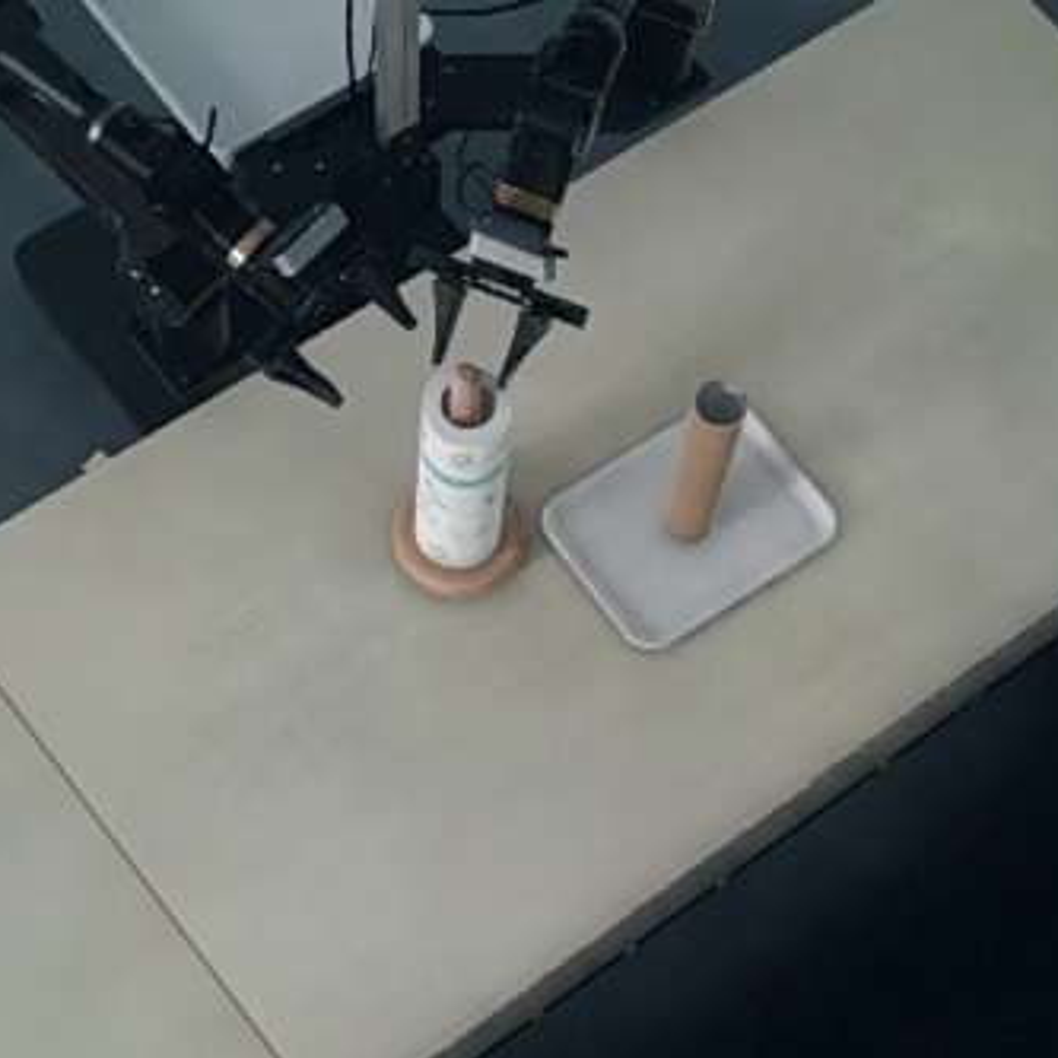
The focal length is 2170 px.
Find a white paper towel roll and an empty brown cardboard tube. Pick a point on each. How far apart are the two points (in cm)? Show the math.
White paper towel roll: pixel (459, 494), depth: about 200.9 cm
Empty brown cardboard tube: pixel (716, 433), depth: about 198.6 cm
Difference in the image plane: about 24.2 cm
Depth difference = 200.9 - 198.6 = 2.3 cm
Distance = sqrt(difference in the image plane^2 + depth difference^2) = sqrt(24.2^2 + 2.3^2) = 24.3 cm
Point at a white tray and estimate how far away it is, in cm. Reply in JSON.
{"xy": [617, 548], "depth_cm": 219.8}
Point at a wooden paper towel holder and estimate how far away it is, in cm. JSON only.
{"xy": [414, 557], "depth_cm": 215.6}
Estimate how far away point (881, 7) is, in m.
2.473
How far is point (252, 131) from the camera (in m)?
2.381
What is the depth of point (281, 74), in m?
2.410
